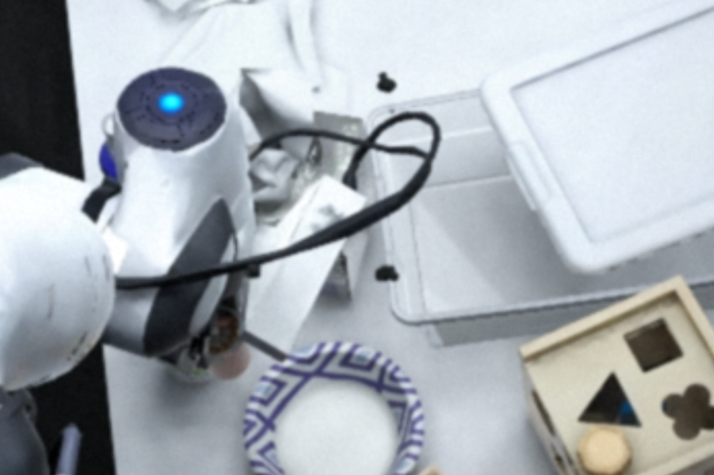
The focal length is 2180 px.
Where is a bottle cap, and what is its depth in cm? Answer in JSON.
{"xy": [613, 457], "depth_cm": 162.0}
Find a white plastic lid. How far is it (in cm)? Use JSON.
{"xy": [624, 139], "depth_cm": 176.9}
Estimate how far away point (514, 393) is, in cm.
181.2
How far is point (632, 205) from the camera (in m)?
1.74
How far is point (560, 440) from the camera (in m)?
1.68
